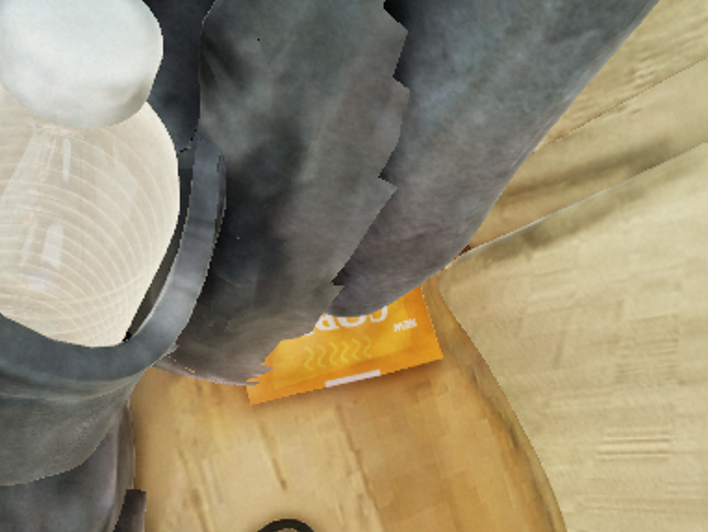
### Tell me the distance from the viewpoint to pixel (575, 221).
About 43.3 cm

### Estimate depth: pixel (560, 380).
About 48.8 cm

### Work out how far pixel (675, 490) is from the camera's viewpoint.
About 43.6 cm

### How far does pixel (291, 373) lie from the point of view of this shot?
About 47.3 cm

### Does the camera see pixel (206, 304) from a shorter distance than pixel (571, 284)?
Yes

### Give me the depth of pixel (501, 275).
About 48.7 cm

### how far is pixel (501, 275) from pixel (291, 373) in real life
About 14.1 cm

